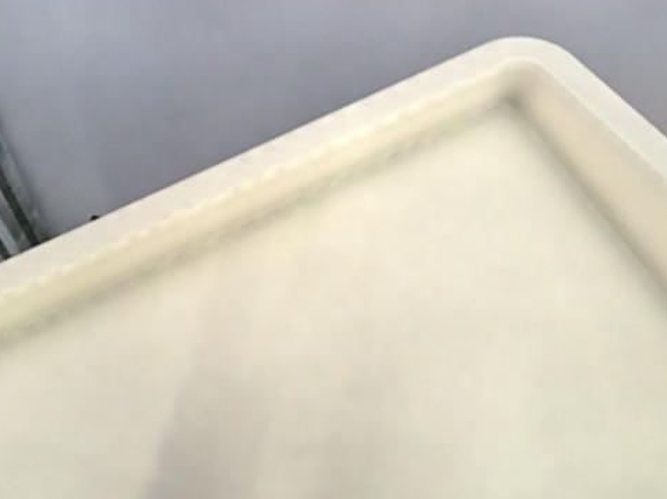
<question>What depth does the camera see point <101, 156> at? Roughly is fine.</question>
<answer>43 cm</answer>
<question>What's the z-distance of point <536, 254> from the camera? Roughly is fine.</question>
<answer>23 cm</answer>
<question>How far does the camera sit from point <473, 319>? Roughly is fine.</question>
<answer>22 cm</answer>
